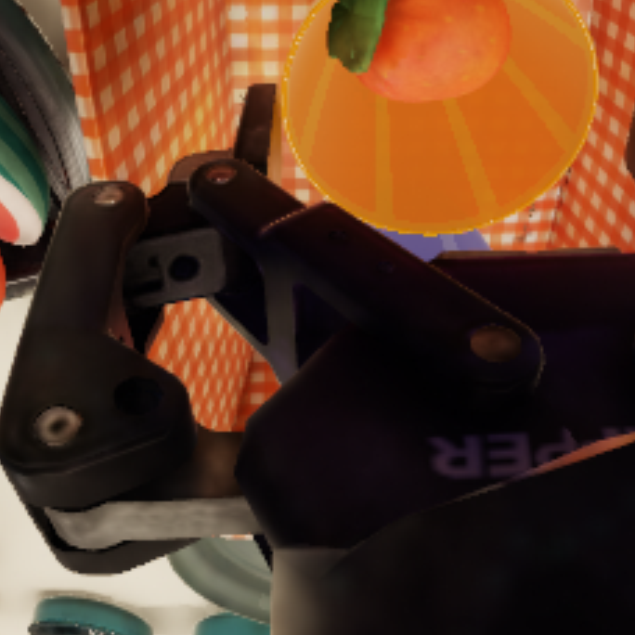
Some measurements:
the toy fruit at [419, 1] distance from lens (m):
0.170
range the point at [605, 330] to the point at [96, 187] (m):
0.082
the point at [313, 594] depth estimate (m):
0.058
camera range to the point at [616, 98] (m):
0.216
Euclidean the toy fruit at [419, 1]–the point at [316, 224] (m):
0.104
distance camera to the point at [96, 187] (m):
0.113
